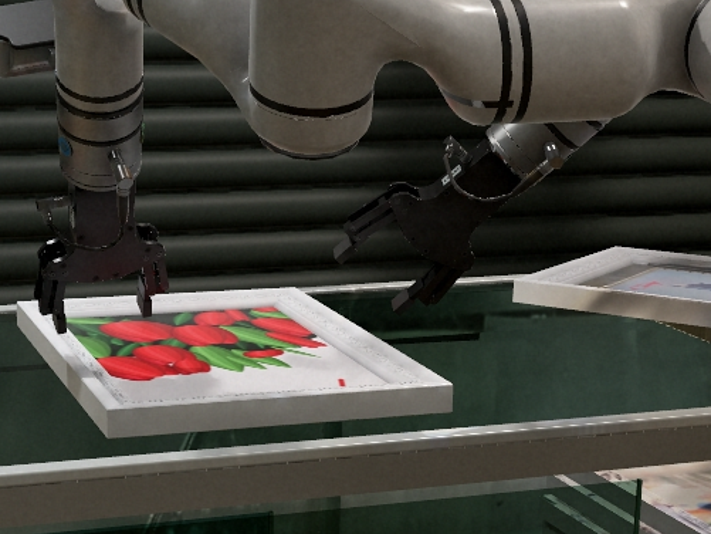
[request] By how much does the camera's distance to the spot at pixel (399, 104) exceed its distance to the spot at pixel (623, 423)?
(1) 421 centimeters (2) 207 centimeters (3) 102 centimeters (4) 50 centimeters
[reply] (2)
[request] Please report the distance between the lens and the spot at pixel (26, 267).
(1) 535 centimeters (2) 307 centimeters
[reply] (2)
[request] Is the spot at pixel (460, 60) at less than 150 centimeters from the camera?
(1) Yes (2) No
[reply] (1)
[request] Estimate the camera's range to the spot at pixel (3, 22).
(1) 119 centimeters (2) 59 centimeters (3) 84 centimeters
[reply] (1)
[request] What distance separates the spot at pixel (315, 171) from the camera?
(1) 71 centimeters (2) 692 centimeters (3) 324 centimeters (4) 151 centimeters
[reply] (3)
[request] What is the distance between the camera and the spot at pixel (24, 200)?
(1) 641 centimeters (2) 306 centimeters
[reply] (2)
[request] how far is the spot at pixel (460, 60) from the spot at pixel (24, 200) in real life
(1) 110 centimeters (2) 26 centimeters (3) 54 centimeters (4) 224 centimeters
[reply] (4)
